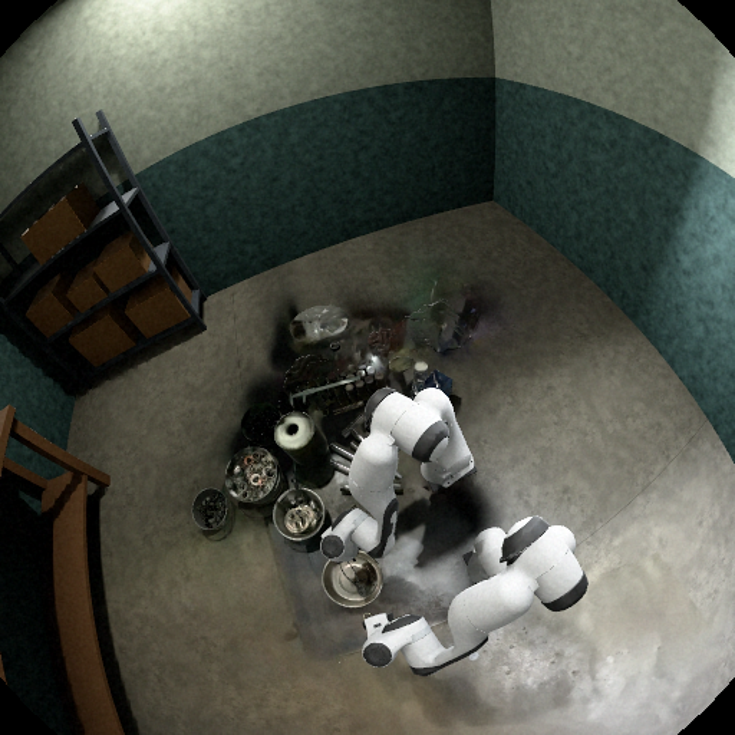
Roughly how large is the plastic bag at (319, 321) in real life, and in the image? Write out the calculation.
Real span ~ 33.7 cm
Opposite edges: (290, 332), (345, 313)
Span in pixels = sqrt((345 - 290)**2 + (332 - 313)**2) = 58 px
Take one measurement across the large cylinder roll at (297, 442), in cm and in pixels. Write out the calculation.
Real span ~ 16.4 cm
Opposite edges: (287, 453), (315, 424)
Span in pixels = sqrt((315 - 287)**2 + (453 - 424)**2) = 40 px
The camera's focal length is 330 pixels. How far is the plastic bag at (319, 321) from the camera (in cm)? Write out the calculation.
Depth = focal length * real span / span in pixels = 330 * 33.7 / 58 = 191.7 cm
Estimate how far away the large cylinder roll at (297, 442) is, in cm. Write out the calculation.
Depth = focal length * real span / span in pixels = 330 * 16.4 / 40 = 135.3 cm
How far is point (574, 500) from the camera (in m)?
1.120
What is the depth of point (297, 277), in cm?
221.5
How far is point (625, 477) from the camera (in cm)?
111.0
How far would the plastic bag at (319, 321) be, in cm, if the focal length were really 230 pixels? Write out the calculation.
Depth = focal length * real span / span in pixels = 230 * 33.7 / 58 = 133.6 cm
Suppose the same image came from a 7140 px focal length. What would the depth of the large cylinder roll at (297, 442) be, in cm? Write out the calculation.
Depth = focal length * real span / span in pixels = 7140 * 16.4 / 40 = 2927.4 cm
